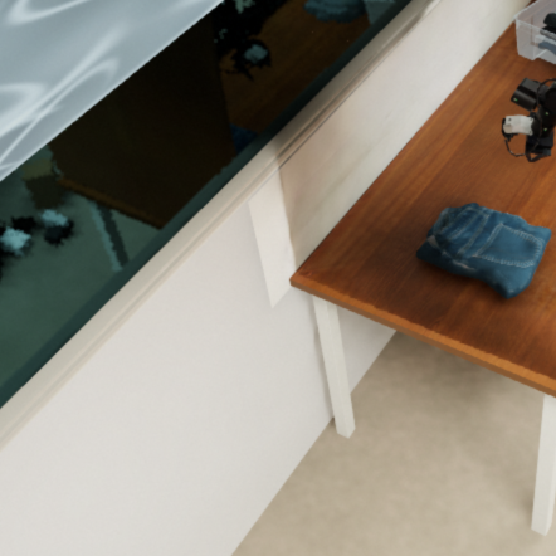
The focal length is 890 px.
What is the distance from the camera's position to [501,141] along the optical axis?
2.630 meters

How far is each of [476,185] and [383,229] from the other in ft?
1.006

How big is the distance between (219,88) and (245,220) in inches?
13.14

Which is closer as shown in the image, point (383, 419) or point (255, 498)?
point (255, 498)

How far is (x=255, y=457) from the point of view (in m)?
2.584

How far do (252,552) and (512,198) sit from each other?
1.273 m

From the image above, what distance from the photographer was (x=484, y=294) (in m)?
2.241

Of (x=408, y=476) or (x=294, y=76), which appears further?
(x=408, y=476)

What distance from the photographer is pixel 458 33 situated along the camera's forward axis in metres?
2.722

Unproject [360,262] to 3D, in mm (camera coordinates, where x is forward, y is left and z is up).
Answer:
(2380, -219, 42)

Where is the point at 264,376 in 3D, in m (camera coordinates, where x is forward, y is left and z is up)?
(2.458, 0.036, -0.269)

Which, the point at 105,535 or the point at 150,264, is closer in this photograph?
the point at 150,264

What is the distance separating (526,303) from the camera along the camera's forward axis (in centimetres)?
220.2

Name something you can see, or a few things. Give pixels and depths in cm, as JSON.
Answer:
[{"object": "blue folded jeans", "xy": [511, 271], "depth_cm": 221.0}]

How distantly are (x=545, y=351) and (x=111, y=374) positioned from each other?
99.6 cm

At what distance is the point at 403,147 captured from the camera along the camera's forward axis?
267.7 cm

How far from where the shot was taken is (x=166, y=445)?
2166mm

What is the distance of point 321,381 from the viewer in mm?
2778
